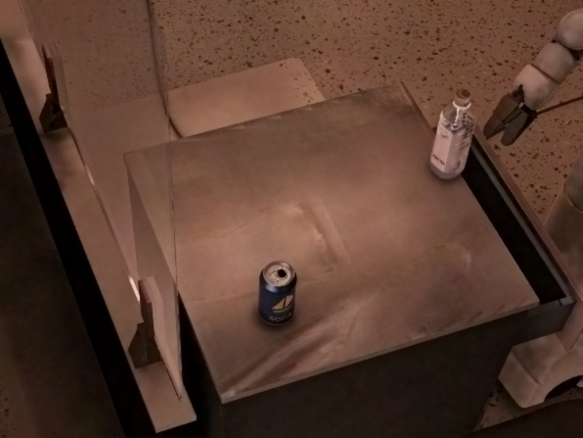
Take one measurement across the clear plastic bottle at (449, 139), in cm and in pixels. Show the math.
Physical size ≈ 6.9 cm
Opposite edges: (435, 136), (470, 144)
Size in pixels = √((470 − 435)² + (144 − 136)²) = 36 px
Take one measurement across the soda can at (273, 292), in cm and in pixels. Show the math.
Physical size ≈ 6.3 cm
Opposite edges: (259, 292), (295, 293)
Size in pixels = √((295 − 259)² + (293 − 292)²) = 36 px
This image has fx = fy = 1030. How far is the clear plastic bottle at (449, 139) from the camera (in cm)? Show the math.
Depth = focal length × physical size / size in pixels = 1030 × 6.9 / 36 = 197.4 cm
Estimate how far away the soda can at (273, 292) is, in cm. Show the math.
Depth = focal length × physical size / size in pixels = 1030 × 6.3 / 36 = 180.2 cm
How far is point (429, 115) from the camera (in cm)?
332.1
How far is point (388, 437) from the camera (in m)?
2.182
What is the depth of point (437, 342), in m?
1.893
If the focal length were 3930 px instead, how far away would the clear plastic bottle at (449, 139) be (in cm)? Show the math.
Depth = focal length × physical size / size in pixels = 3930 × 6.9 / 36 = 753.2 cm
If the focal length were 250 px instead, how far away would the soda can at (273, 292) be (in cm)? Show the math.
Depth = focal length × physical size / size in pixels = 250 × 6.3 / 36 = 43.8 cm
